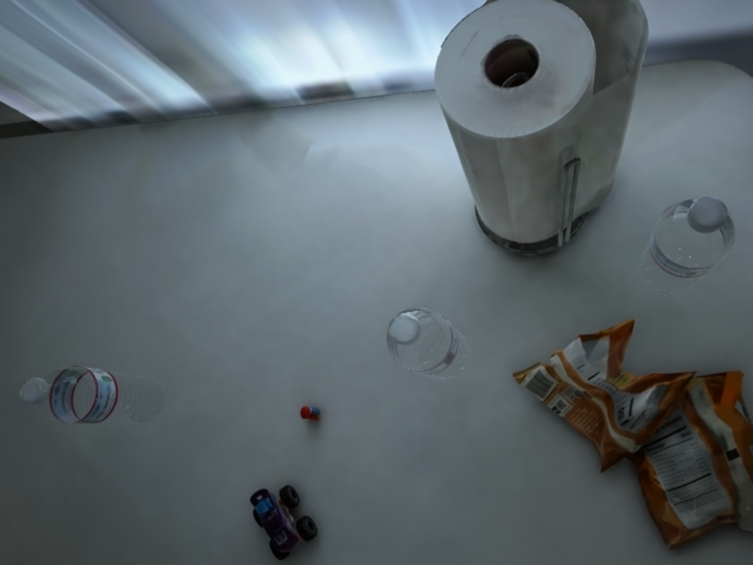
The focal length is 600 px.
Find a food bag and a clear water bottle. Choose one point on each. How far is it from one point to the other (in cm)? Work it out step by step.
Food bag: at (609, 406), depth ~ 59.7 cm
Clear water bottle: at (675, 250), depth ~ 51.9 cm
Offset across the image ~ 15.4 cm
Depth offset = 59.7 - 51.9 = 7.8 cm
Total distance = sqrt(offset across the image**2 + depth offset**2) = sqrt(15.4**2 + 7.8**2) = 17.3 cm
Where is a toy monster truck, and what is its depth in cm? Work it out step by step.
Location: (283, 539)
Edge pixels: (264, 488), (297, 543)
Span in pixels = sqrt((297 - 264)**2 + (543 - 488)**2) = 64 px
Physical span ~ 7.1 cm
Depth = focal length * physical span / span in pixels = 600 * 7.1 / 64 = 66.6 cm
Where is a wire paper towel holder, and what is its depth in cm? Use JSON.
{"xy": [565, 175], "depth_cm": 49.2}
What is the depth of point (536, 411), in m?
0.669
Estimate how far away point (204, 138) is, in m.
0.885
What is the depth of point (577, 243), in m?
0.699
